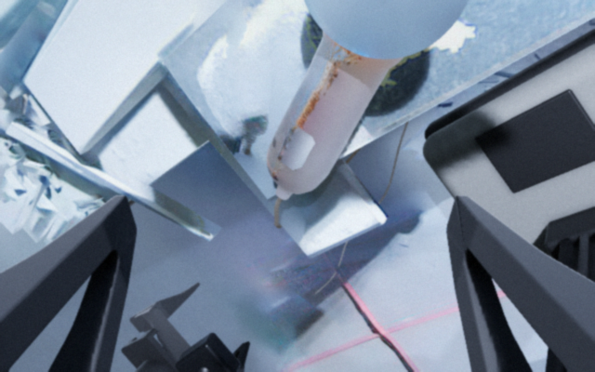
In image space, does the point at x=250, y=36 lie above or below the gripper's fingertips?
The point at x=250, y=36 appears above the gripper's fingertips in the photo.
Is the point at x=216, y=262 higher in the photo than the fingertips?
No.
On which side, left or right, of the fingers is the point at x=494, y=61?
The answer is right.
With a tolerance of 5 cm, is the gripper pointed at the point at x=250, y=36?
no
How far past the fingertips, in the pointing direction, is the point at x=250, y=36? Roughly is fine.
I'd say 36 cm.
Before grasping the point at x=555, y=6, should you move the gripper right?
yes
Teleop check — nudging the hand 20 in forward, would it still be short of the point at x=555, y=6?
no
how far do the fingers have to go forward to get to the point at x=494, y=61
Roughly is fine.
Around 26 cm forward.
